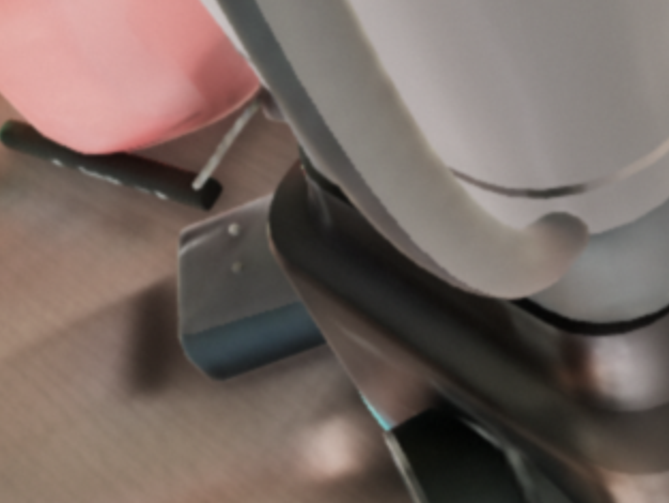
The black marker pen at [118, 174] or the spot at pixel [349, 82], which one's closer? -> the spot at pixel [349, 82]
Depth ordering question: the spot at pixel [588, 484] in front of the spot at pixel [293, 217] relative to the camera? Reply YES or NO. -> YES
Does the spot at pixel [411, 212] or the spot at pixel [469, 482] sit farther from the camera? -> the spot at pixel [469, 482]
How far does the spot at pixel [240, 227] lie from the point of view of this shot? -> 47.5 cm
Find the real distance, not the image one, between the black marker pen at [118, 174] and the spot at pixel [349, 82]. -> 46.7 cm
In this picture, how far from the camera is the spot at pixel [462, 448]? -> 30.4 cm
